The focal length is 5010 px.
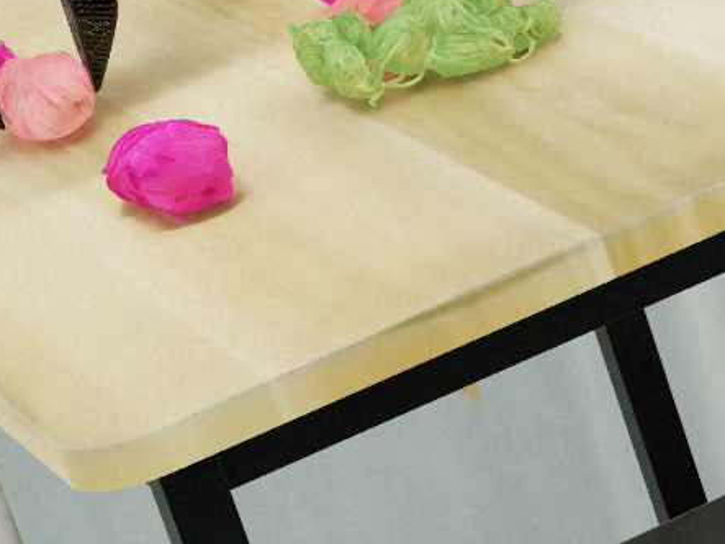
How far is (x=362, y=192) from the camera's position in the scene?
8.269 feet

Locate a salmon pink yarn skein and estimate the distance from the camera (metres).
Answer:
[38, 84], 2.797 metres

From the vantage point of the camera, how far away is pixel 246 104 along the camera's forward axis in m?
2.753

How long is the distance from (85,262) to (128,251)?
0.077ft

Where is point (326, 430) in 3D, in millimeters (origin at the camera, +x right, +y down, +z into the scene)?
(-17, 74, 2350)

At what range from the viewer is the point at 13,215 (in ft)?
8.843

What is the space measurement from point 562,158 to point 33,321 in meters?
0.276

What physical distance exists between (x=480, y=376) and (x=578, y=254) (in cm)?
8.5

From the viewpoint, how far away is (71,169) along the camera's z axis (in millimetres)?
2745

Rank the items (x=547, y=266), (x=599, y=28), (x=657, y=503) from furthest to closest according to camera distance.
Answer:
(x=657, y=503), (x=599, y=28), (x=547, y=266)

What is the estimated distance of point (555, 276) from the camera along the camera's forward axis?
2.324 metres

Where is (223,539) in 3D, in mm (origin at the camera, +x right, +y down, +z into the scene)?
(-65, 125, 2339)

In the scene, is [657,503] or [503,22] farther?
[657,503]

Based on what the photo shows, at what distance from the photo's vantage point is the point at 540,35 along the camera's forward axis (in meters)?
2.667

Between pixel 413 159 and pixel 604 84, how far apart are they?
10.6cm

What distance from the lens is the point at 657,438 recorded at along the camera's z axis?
11.091 ft

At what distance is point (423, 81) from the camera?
267.9 centimetres

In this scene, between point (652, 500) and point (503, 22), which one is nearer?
point (503, 22)
